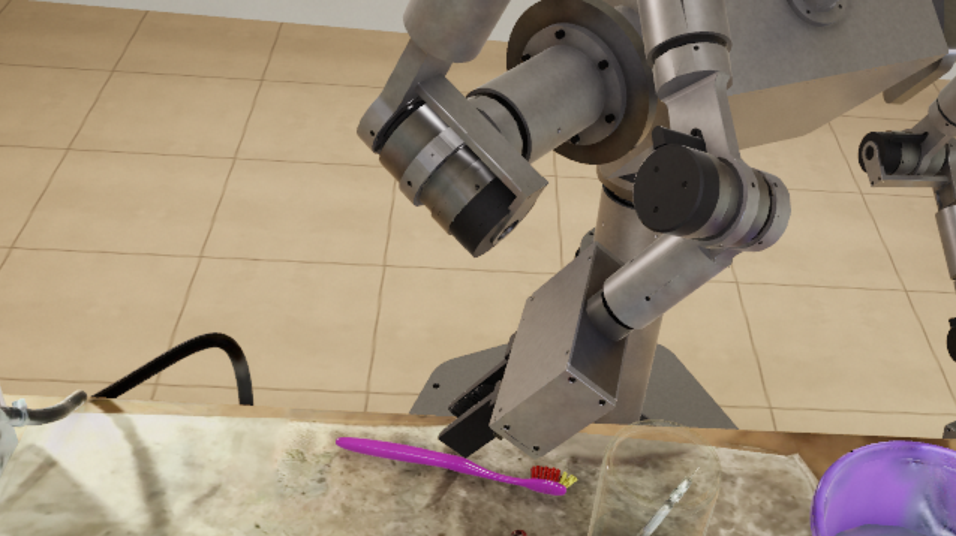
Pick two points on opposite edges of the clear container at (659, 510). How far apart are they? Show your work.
Physical size ≈ 8.4 cm
Edge pixels: (594, 496), (710, 522)
Size in the image = sqrt((710 - 594)^2 + (522 - 496)^2) = 119 px
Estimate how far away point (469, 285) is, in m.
2.53
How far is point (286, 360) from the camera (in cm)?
228.2
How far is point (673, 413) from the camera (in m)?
1.81
